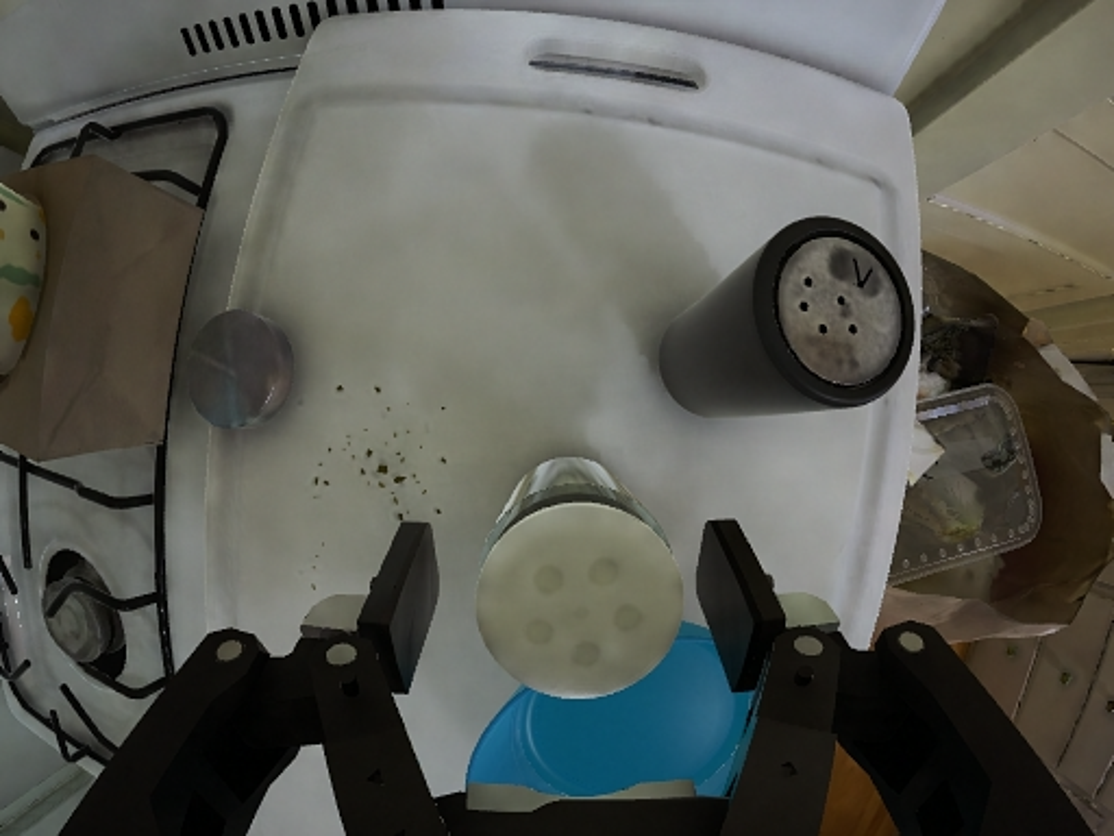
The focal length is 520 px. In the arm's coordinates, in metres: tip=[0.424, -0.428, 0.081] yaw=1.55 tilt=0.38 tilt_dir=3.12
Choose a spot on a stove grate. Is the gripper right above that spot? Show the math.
Stove grate: pixel (159, 584)
Going straight down, the gripper lands at: (565, 506)
Gap right in the picture ≈ -0.224 m
Gap up in the picture ≈ -0.063 m
Picture right, in the arm's axes = (cos(yaw), sin(yaw)) = (cos(1.55), sin(1.55)) = (0.021, 1.000)
Picture up, in the arm's axes = (-sin(yaw), cos(yaw)) = (-1.000, 0.021)
Move = gap right · picture right + gap up · picture up = -0.224 · (0.021, 1.000) + (-0.063) · (-1.000, 0.021) = (0.058, -0.225) m
Goal = tip + move = (0.424, -0.428) + (0.058, -0.225) = (0.482, -0.653) m
Distance to move = √(0.058² + (-0.225)²) = 0.232 m
Lined up (within 0.02 m)? 0.232 ≥ 0.02, so no
